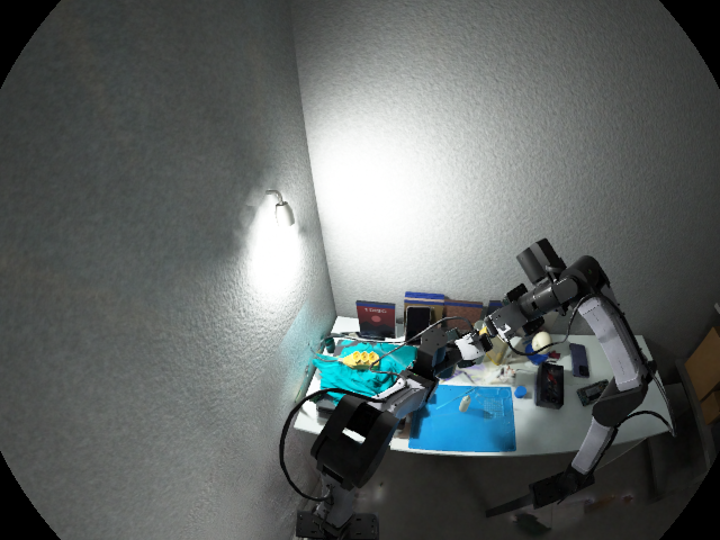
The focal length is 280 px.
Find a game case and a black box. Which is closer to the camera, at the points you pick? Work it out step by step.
Game case: at (385, 325), depth ≈ 97.1 cm
Black box: at (549, 397), depth ≈ 68.1 cm
Compare the depths: 68.1 < 97.1
Closer to the camera: black box
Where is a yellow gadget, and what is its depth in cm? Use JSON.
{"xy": [354, 362], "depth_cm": 76.1}
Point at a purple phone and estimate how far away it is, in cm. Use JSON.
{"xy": [577, 367], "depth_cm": 74.1}
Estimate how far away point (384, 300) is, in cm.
101.6
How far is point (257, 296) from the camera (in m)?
0.586
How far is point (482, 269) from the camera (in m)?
0.827
